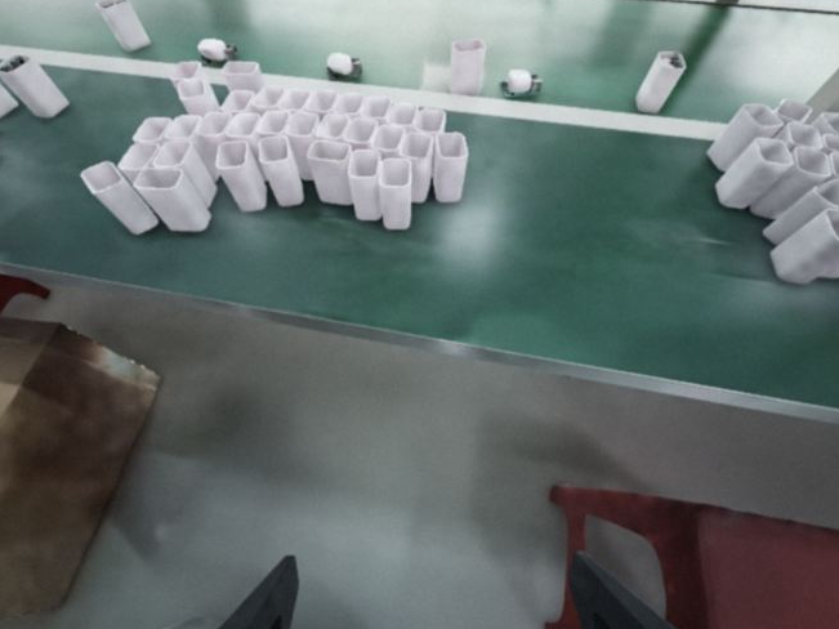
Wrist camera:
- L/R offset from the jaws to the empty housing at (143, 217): 28.6 cm left.
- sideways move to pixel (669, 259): 25.8 cm right.
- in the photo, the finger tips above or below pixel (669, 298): Below.
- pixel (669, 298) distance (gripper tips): 34.6 cm.
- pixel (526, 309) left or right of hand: Right.
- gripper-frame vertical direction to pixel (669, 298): Up.
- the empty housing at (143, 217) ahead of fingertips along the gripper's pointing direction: 29.8 cm.
